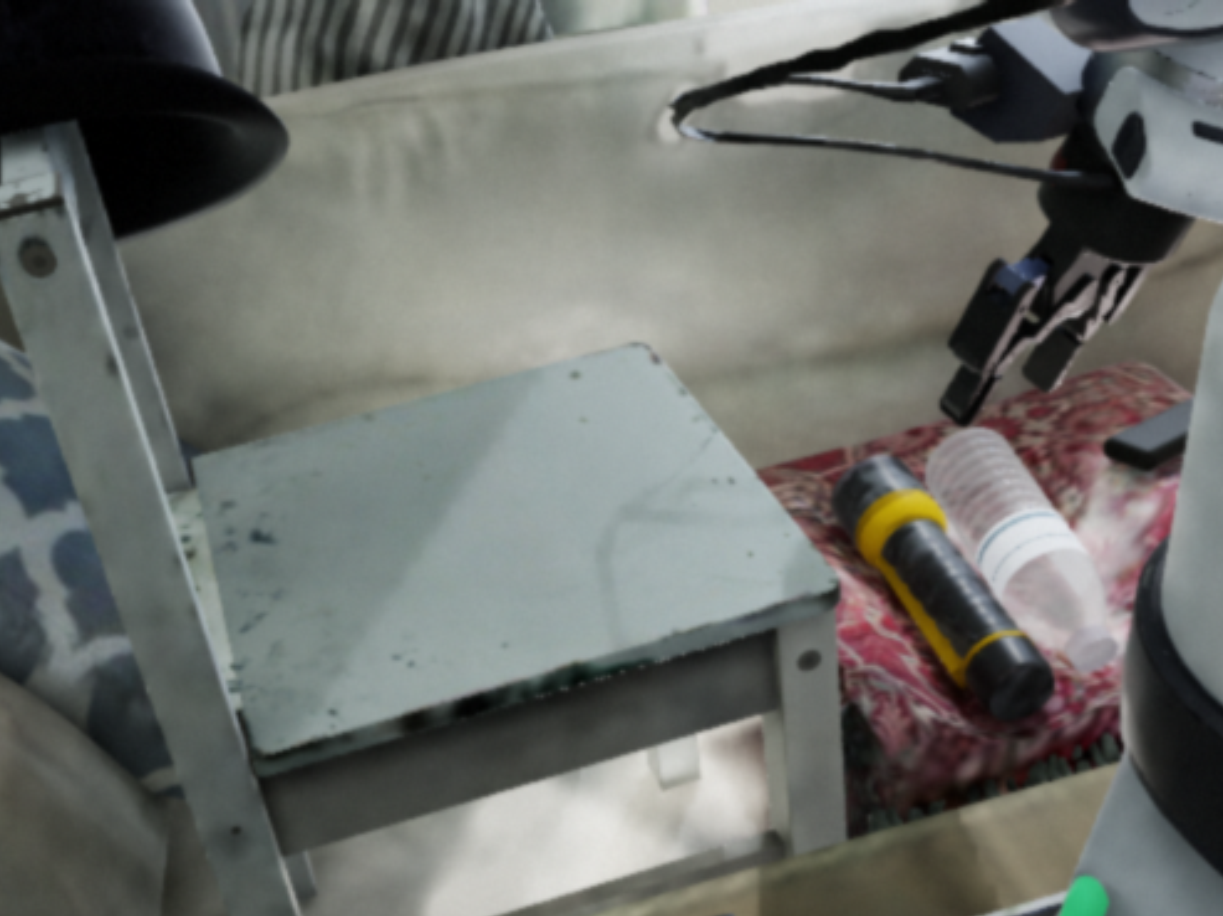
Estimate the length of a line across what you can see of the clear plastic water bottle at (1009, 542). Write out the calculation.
True size ≈ 5.9 cm
Opposite edges: (977, 564), (1056, 511)
Apparent size = √((1056 - 977)² + (564 - 511)²) = 95 px
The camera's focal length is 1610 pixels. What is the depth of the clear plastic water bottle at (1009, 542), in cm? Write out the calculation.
Distance = focal length × true size / apparent size = 1610 × 5.9 / 95 = 100.0 cm
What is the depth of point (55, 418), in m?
0.563
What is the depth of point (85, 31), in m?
0.595
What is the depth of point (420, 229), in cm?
117.4
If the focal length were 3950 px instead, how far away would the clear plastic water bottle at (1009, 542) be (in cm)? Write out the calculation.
Distance = focal length × true size / apparent size = 3950 × 5.9 / 95 = 245.3 cm
